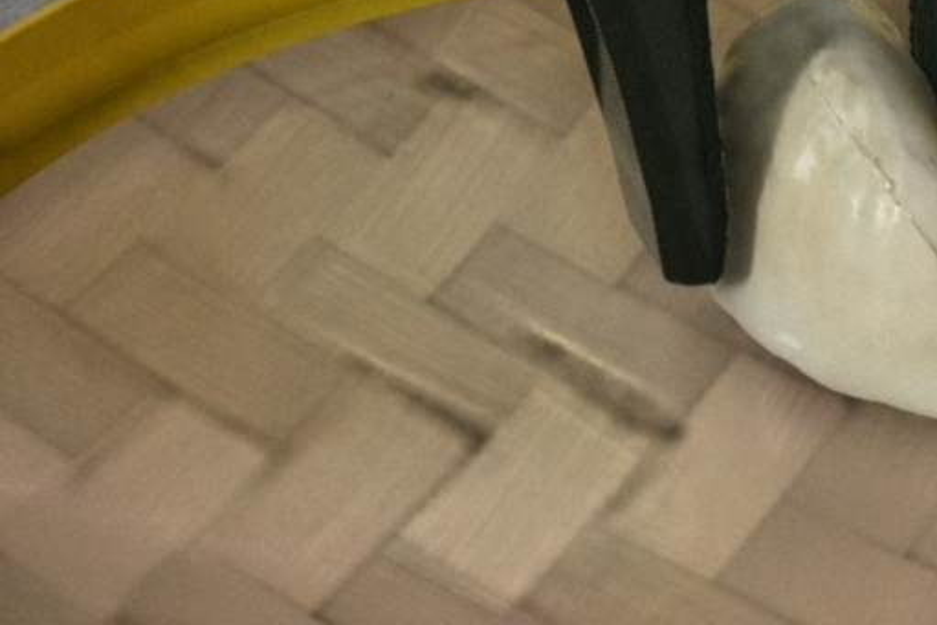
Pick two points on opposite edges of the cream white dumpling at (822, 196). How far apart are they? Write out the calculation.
Real span ≈ 4.5 cm
Opposite edges: (752, 20), (908, 410)
Span in the image = √((908 - 752)² + (410 - 20)²) = 420 px
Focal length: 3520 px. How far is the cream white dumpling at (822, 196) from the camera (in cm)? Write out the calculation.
Depth = focal length · real span / span in the image = 3520 · 4.5 / 420 = 37.7 cm
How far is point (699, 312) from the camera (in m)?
0.383
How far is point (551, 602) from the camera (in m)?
0.354
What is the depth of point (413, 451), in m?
0.366
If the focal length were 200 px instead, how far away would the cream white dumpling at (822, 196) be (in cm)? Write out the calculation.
Depth = focal length · real span / span in the image = 200 · 4.5 / 420 = 2.1 cm
